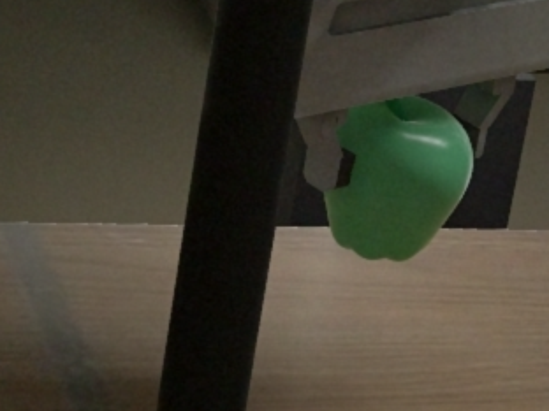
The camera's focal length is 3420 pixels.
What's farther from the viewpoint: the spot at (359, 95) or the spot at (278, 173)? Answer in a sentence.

The more distant is the spot at (359, 95).

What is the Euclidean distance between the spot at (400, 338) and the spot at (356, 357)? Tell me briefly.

roughly 0.03 m

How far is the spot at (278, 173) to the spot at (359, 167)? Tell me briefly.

roughly 0.75 m

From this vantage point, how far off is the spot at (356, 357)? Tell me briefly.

Somewhere near 1.68 m.

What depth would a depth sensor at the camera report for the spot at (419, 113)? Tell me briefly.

Around 1.57 m.

